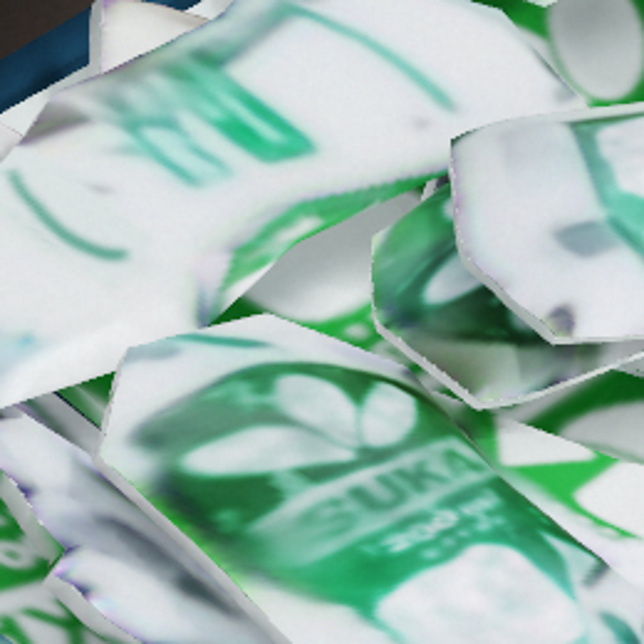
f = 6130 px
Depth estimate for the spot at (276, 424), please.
around 1.30m
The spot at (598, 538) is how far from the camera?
around 1.30m
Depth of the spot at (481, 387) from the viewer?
around 1.31m
